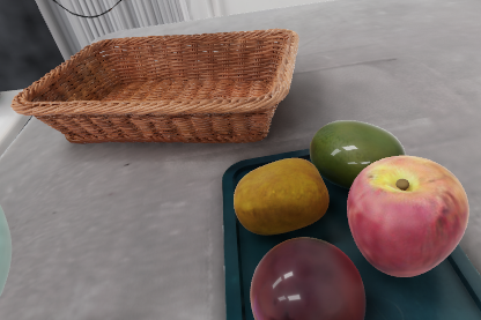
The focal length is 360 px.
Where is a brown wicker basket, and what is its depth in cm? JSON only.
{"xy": [190, 102], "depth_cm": 33.8}
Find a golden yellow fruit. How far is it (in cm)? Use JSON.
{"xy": [305, 198], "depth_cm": 24.6}
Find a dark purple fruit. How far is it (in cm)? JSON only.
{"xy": [288, 300], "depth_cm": 16.8}
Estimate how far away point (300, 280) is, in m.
0.171
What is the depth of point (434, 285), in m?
0.229
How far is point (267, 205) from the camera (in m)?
0.245
